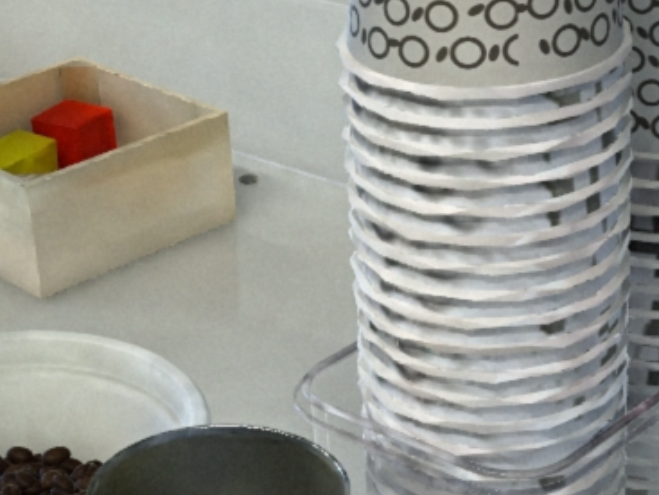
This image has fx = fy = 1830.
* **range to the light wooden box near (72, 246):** 91.6 cm.
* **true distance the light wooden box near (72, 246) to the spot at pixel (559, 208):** 42.2 cm.
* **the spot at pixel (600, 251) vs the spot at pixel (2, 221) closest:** The spot at pixel (600, 251).
